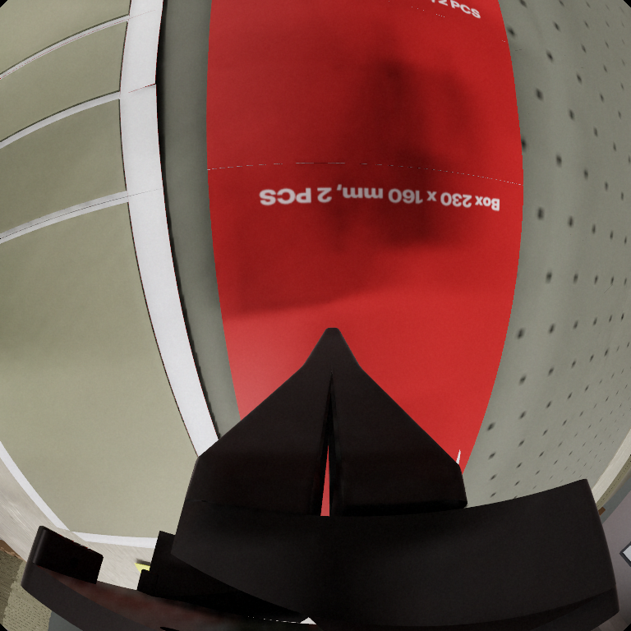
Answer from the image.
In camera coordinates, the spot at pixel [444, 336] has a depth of 5.9in.
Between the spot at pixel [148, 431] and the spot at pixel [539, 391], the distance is 11.3in.
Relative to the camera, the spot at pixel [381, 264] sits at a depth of 5.1in.
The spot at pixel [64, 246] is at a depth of 3.9in.
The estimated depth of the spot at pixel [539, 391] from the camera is 8.0in.
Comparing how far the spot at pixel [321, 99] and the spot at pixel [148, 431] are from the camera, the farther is the spot at pixel [148, 431].
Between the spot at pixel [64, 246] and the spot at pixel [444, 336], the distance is 7.5in.
